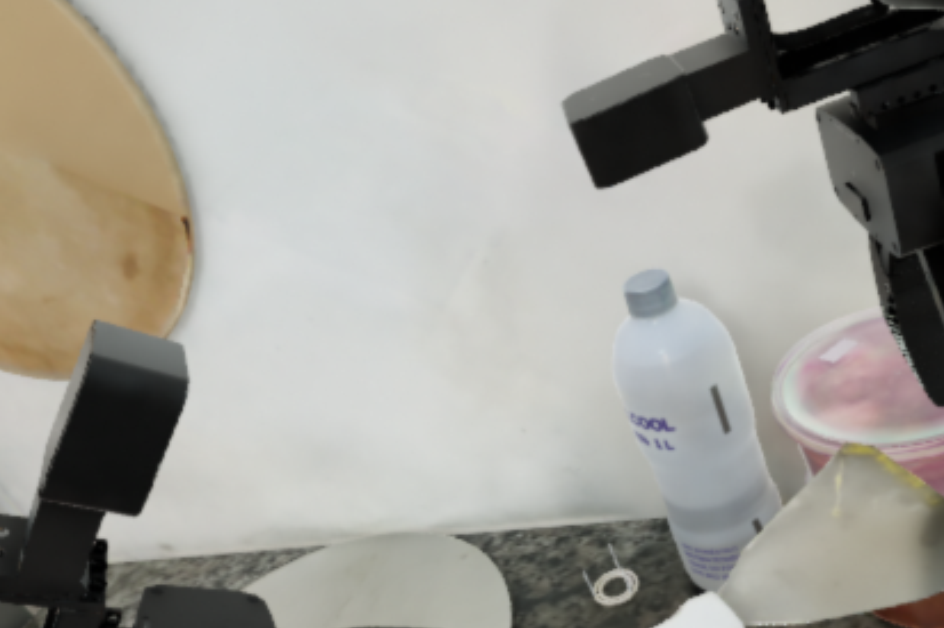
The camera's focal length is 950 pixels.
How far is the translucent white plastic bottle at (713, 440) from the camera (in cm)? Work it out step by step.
Physical span ≈ 7.2 cm
Endpoints: (649, 462), (753, 427)
Apparent span = sqrt((753 - 649)^2 + (462 - 427)^2) = 110 px
Depth = focal length * physical span / apparent span = 950 * 7.2 / 110 = 62.2 cm
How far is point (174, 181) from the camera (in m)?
0.706
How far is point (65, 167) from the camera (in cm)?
72.2
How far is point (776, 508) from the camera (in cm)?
66.3
